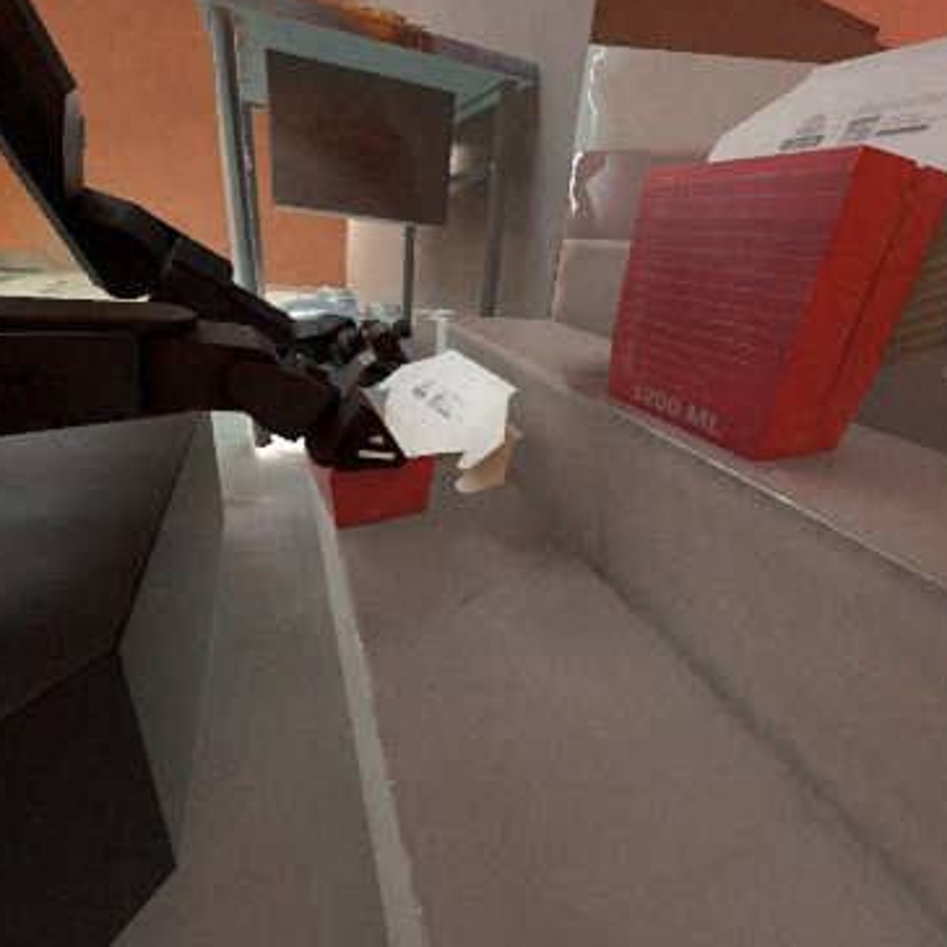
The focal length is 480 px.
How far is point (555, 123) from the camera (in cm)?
93.9
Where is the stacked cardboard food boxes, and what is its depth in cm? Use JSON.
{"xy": [677, 238], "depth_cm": 39.1}
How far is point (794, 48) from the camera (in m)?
0.98
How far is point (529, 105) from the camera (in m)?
1.02
